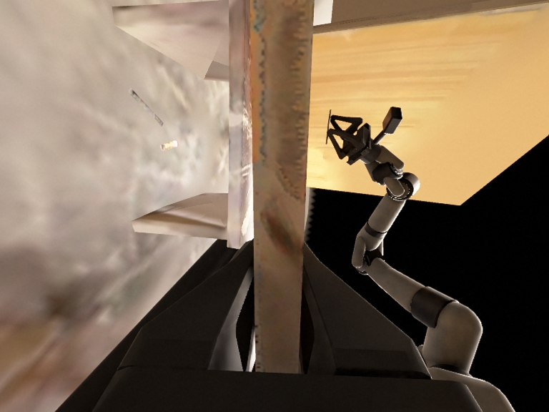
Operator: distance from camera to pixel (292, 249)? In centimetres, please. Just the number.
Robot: 7.3
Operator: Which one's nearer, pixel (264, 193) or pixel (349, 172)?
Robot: pixel (264, 193)
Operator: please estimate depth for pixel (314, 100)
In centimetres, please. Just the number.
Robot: 104.8
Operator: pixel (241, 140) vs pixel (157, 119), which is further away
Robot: pixel (157, 119)
